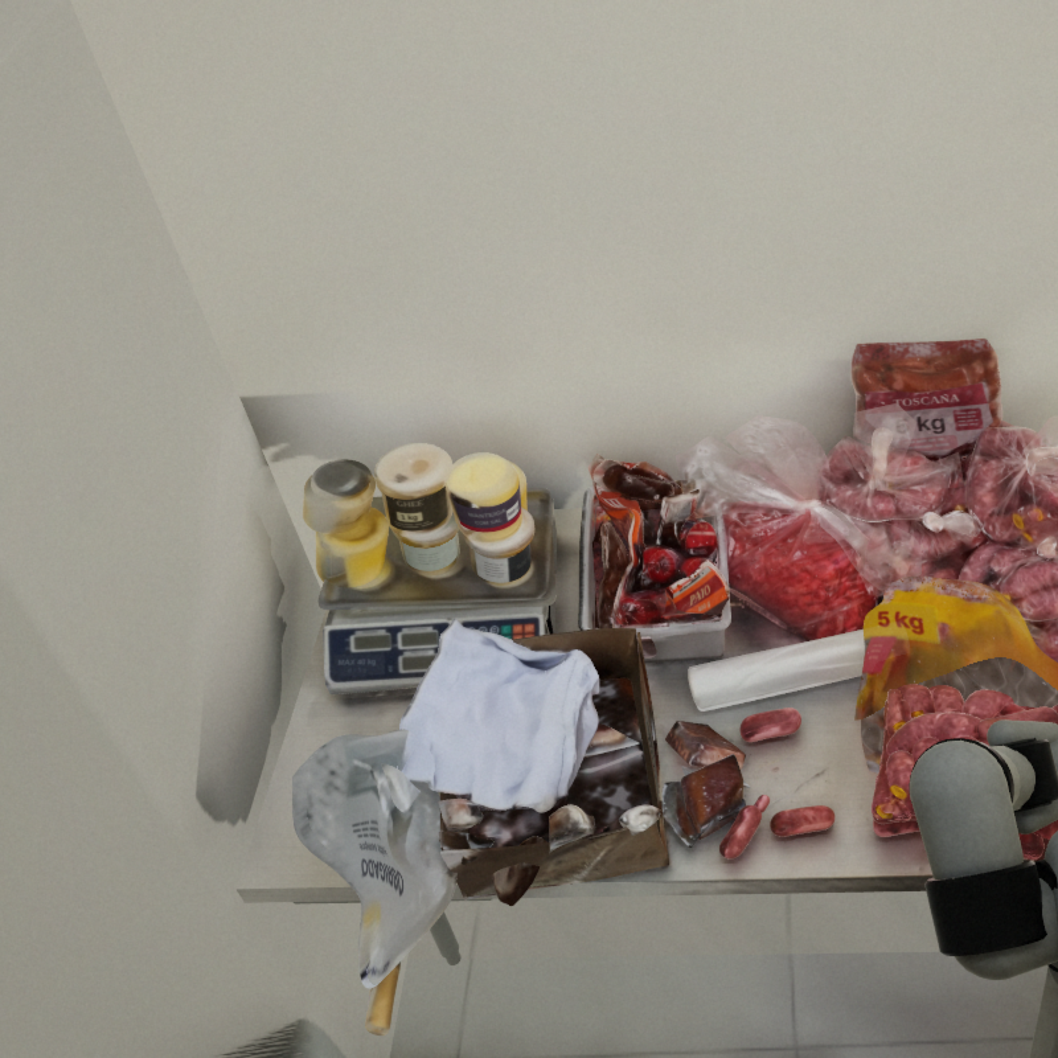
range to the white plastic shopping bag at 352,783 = 1.53 m
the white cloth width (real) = 0.23 m
